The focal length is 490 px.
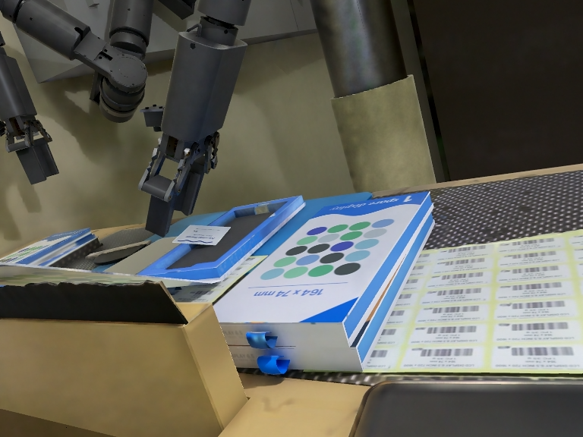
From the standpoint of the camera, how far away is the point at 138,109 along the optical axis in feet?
4.088

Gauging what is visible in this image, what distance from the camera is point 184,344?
24.2cm

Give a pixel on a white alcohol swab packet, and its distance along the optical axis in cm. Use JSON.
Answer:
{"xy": [217, 232], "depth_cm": 57.0}

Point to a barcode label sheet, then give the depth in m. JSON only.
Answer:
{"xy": [537, 314], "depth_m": 0.263}

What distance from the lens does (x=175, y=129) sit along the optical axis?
468 millimetres

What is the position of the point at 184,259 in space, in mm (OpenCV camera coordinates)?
(-114, 44, 522)

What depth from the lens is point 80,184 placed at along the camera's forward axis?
3.608 ft

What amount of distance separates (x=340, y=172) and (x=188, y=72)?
1.640 meters

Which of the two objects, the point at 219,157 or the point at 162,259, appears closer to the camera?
the point at 162,259

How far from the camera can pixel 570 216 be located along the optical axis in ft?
1.218

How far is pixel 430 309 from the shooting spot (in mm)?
300

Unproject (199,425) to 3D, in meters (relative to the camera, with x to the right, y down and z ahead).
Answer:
(-0.050, 0.111, 0.263)

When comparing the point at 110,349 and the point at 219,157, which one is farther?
the point at 219,157

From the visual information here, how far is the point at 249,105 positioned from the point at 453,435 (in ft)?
4.921

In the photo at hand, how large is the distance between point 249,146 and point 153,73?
15.73 inches

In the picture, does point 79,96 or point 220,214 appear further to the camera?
point 79,96

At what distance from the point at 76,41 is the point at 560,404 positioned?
83.6 cm

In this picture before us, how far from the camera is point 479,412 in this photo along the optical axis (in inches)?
7.78

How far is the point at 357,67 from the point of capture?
2.756 feet
